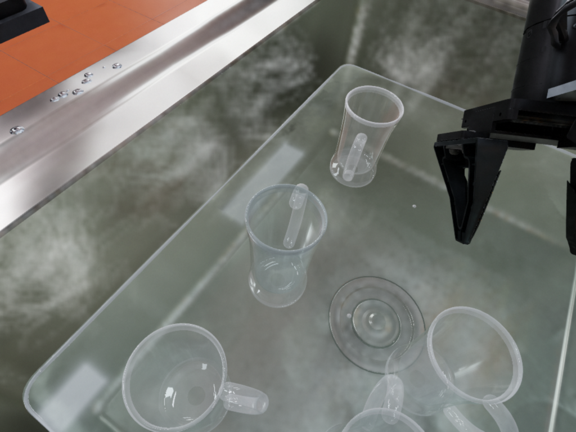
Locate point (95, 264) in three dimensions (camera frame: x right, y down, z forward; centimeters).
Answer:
(-13.6, 3.4, 25.0)

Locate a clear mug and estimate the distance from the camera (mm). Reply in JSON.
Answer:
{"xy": [280, 193], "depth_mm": 344}

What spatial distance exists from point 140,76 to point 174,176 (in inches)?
2.94

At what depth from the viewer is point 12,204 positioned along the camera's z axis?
186 millimetres

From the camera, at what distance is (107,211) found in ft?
0.769

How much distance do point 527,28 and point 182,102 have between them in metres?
0.249

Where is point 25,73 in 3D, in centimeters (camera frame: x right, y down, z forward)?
(-111.1, -60.3, 149.5)

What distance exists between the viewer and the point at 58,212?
0.659 ft

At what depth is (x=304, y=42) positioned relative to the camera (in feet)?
1.182

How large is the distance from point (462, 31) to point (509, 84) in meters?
0.081

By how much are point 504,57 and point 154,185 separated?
38.8cm

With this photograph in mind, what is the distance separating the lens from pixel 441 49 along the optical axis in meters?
0.416

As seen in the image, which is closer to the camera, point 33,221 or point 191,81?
point 33,221

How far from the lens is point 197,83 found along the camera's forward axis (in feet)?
0.834

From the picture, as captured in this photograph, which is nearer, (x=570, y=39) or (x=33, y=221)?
(x=33, y=221)

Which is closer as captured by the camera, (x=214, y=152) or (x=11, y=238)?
(x=11, y=238)

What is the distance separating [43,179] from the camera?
7.74 inches

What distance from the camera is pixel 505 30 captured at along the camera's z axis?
369 mm
